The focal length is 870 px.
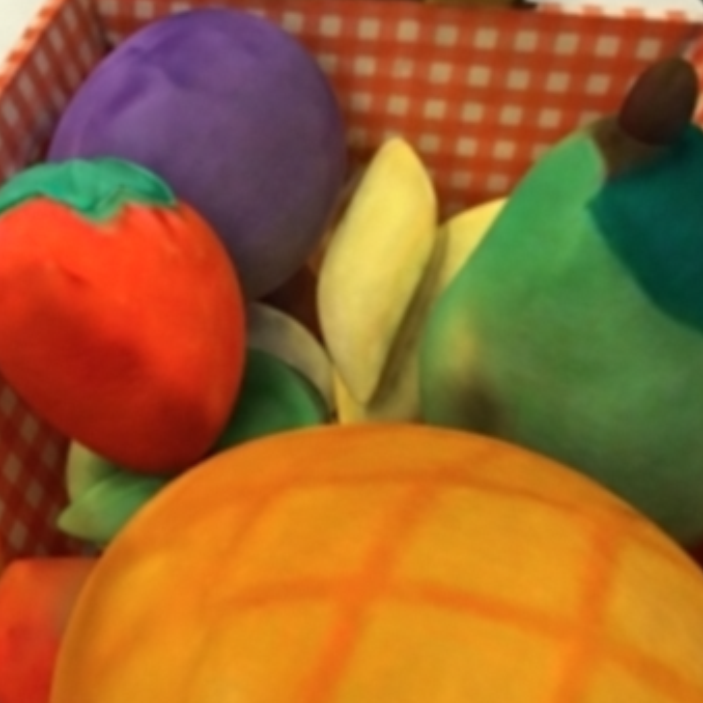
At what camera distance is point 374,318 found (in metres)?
0.19

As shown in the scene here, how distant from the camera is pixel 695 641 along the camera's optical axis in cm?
9.3

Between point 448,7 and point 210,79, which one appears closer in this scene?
point 210,79

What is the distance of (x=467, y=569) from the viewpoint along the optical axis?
90 mm

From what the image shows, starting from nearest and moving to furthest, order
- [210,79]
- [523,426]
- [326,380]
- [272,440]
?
1. [272,440]
2. [523,426]
3. [210,79]
4. [326,380]

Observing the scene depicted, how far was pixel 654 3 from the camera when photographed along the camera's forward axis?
421 millimetres

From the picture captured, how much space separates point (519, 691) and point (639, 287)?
75 millimetres

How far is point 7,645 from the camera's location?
0.607 feet

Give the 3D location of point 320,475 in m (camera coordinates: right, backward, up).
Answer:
(-0.004, -0.106, -0.014)

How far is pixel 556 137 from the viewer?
0.814 feet

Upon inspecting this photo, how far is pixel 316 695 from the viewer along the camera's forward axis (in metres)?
0.08

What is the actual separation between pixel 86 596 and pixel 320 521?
38 mm

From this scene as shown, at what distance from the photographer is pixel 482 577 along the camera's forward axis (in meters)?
0.09

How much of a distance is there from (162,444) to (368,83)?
127mm

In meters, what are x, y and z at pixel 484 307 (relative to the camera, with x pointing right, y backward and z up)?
(0.022, -0.151, 0.008)

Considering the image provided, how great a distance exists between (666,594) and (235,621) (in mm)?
44

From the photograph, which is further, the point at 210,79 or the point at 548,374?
the point at 210,79
